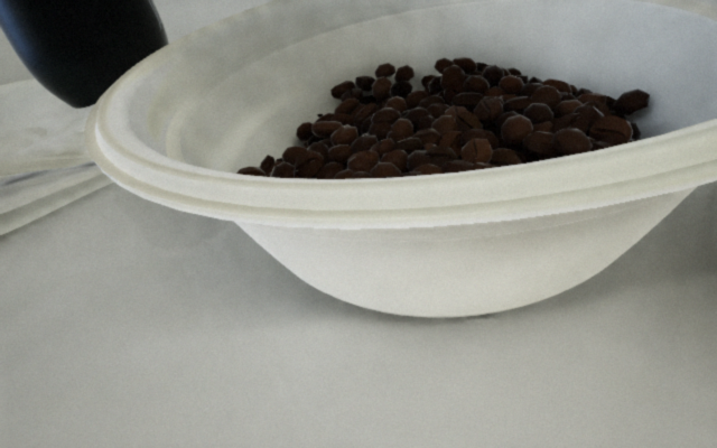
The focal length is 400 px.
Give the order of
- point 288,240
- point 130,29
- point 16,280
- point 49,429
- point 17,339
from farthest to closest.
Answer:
point 130,29 > point 16,280 > point 17,339 > point 49,429 > point 288,240

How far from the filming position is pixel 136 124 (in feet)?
0.260

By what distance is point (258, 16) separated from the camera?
0.452 feet

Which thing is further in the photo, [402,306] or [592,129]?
[592,129]

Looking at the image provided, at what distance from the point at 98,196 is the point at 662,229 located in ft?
0.694

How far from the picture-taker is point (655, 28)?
10.6 centimetres

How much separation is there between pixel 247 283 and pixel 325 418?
49 millimetres

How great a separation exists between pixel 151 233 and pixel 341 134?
0.082 meters

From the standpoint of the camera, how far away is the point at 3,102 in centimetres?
32.0

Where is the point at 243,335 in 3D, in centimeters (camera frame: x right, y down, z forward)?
(-2.9, 2.8, 10.1)

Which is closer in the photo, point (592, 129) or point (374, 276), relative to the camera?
point (374, 276)

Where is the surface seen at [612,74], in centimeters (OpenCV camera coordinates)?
(7.6, -4.5, 11.9)

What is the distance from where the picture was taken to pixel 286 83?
0.144 metres

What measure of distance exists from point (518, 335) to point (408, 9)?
0.411ft

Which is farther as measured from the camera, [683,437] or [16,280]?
[16,280]

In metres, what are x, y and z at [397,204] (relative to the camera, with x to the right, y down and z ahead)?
(0.004, -0.002, 0.038)

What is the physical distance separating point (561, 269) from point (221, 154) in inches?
3.56

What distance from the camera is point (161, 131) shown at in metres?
0.093

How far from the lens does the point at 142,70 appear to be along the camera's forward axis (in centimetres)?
10.2

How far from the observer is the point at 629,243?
0.069 meters

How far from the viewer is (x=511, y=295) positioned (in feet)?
0.236

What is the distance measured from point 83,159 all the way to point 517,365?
20.5 cm

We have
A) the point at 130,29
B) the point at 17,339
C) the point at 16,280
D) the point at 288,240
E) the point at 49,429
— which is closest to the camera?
the point at 288,240
